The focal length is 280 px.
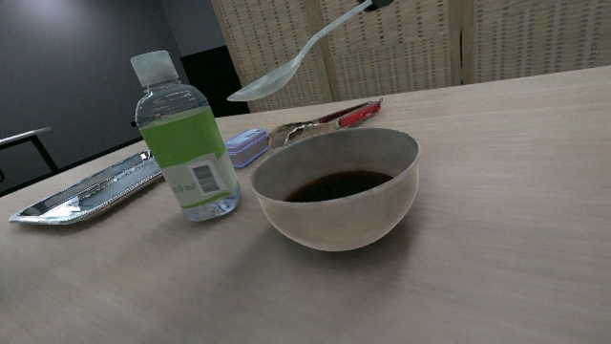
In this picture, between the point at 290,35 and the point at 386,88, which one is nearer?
the point at 386,88

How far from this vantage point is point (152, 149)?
0.786 feet

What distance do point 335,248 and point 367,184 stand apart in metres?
0.069

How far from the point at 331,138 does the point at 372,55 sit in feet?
3.066

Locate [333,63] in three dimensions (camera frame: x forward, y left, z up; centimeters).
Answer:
(114.5, -11.7, 44.9)

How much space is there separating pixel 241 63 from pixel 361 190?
1332 millimetres

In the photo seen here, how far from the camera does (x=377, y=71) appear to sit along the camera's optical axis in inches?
42.12

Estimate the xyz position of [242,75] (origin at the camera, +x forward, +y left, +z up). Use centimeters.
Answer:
(140.0, 32.2, 49.1)

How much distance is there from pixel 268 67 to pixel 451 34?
30.46 inches

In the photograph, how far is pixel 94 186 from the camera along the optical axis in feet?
1.591

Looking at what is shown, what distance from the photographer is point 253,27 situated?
1.245m

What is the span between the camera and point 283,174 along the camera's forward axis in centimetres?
23.7

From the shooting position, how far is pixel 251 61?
1.339m

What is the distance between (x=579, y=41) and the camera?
676 millimetres

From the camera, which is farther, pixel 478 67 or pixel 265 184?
pixel 478 67

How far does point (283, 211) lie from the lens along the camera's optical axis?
0.158 m

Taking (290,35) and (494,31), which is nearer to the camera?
(494,31)
